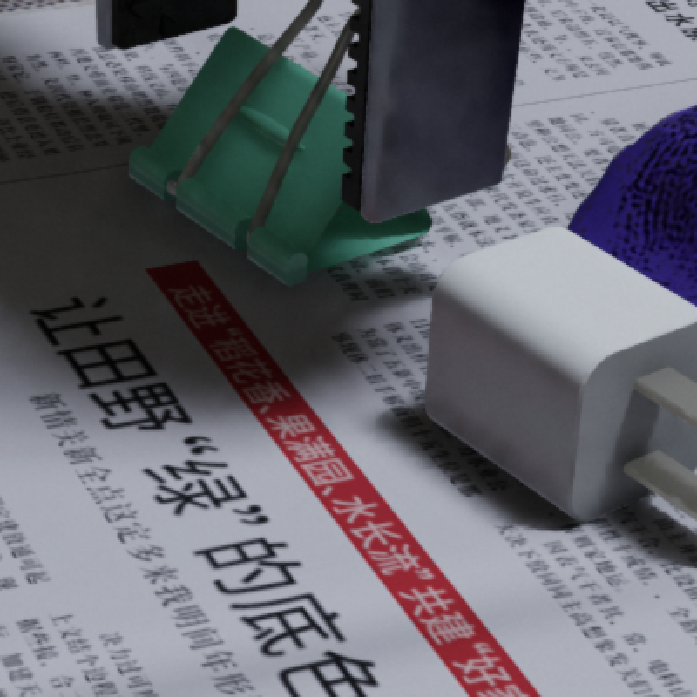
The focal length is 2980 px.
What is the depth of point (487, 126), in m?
0.42
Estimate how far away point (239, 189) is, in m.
0.45
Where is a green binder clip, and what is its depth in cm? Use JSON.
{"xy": [290, 206], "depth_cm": 43.8}
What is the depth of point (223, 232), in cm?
44.2
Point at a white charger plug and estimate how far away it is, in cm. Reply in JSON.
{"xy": [534, 335], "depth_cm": 37.8}
